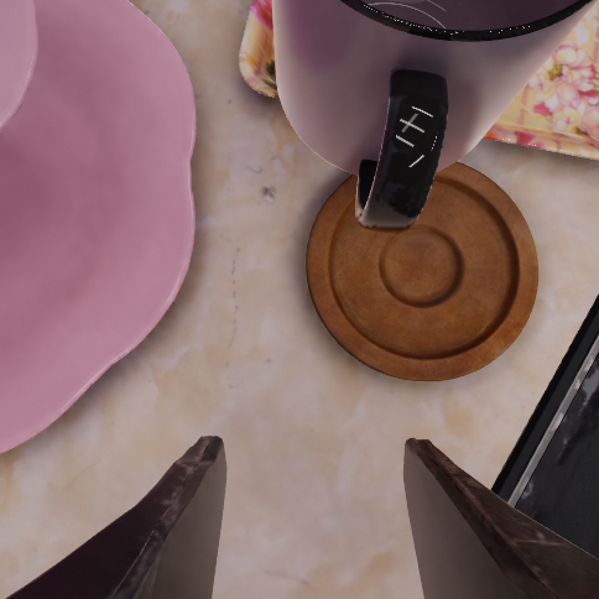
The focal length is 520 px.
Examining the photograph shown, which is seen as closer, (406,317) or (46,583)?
(46,583)

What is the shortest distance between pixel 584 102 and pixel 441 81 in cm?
19.7

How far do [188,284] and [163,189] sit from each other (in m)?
0.047

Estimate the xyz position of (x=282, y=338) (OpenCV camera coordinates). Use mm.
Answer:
(-8, 19, 251)

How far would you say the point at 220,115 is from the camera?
27.1 cm

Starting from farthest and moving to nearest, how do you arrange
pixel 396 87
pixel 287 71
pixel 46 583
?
1. pixel 287 71
2. pixel 396 87
3. pixel 46 583

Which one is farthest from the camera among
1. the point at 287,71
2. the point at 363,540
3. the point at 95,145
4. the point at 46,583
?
the point at 95,145

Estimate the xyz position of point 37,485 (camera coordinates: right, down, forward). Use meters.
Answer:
(-0.121, 0.086, 0.237)

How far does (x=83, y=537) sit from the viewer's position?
0.234 metres

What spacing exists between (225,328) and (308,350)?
1.65 inches

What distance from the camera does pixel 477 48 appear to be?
0.381 ft

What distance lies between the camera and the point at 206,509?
9.9 cm

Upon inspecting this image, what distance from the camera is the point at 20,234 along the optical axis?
255 millimetres

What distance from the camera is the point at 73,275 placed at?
25.0cm

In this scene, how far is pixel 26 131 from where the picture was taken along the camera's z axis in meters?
0.264

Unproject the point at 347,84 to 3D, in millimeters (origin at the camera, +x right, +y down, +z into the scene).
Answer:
(13, -59, 142)

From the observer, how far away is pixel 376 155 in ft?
0.570

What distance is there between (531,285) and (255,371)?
0.451ft

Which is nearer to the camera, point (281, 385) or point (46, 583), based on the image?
point (46, 583)

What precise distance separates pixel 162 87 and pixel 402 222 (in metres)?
0.168

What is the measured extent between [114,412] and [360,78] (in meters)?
0.187

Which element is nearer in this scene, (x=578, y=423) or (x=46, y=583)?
(x=46, y=583)

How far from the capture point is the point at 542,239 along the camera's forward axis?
0.262 metres
